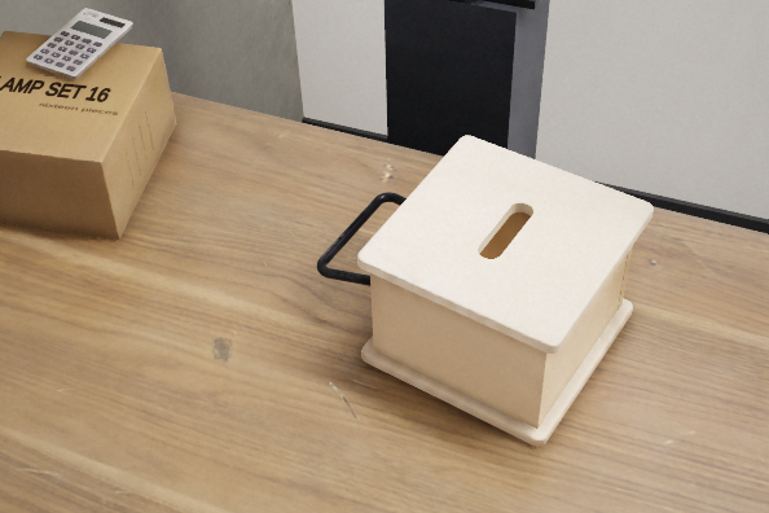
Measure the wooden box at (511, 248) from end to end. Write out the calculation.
Physical size ≈ 18.3 cm
Endpoints: (438, 397), (552, 166)
Size in the image = √((552 − 438)² + (397 − 166)²) = 258 px
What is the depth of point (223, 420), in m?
0.86
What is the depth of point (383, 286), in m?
0.82
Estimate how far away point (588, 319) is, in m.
0.82
